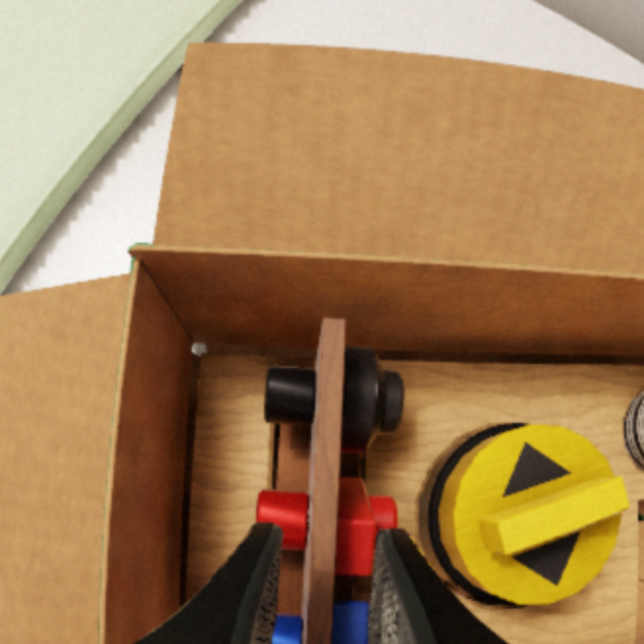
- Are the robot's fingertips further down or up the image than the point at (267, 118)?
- down
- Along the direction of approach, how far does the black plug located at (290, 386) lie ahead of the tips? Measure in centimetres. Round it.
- 7 cm
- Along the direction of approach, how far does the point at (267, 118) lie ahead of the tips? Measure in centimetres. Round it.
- 3 cm
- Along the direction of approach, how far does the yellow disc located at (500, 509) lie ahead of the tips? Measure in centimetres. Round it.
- 5 cm
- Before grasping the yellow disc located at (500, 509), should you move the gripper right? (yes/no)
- yes
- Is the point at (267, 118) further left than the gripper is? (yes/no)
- yes
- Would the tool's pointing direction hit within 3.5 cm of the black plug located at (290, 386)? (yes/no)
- yes
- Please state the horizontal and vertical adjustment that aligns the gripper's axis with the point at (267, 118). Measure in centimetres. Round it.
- 1 cm to the left, 9 cm up
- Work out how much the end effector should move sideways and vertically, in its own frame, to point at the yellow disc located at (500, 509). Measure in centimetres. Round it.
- 5 cm to the right, 2 cm down
